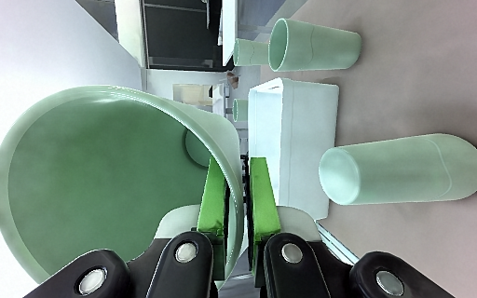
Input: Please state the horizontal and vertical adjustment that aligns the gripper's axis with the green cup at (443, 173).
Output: Right by 222 mm and down by 74 mm.
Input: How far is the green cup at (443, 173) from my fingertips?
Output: 252 mm.
